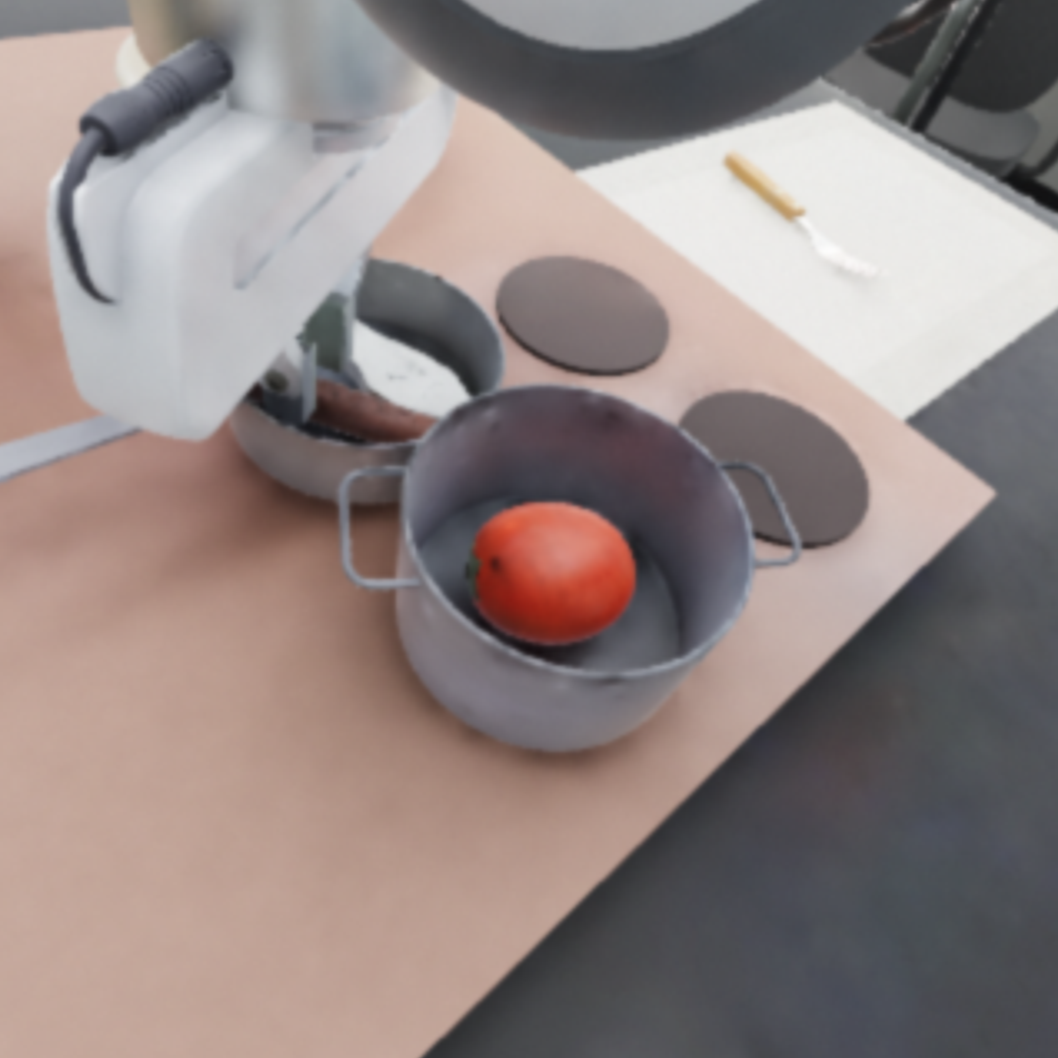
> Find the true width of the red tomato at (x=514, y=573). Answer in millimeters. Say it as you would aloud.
Sixty millimetres.
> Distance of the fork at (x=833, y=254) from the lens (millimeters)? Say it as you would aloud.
Six hundred sixteen millimetres.
